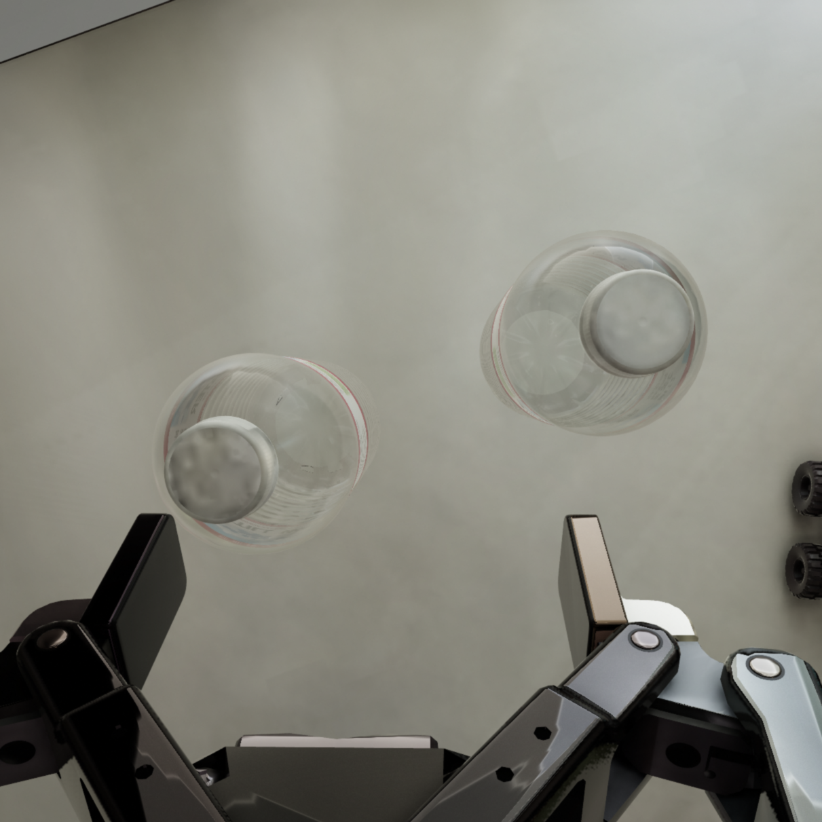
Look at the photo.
[INFO] the toy monster truck at (x=817, y=570) separation from fingertips: 275 mm.
[INFO] pixel (x=184, y=34) L/R of the fingertips: Left.
[INFO] lateral correction for pixel (x=91, y=263): Left.
[INFO] L/R of pixel (x=656, y=518) w.r.t. gripper: Right.
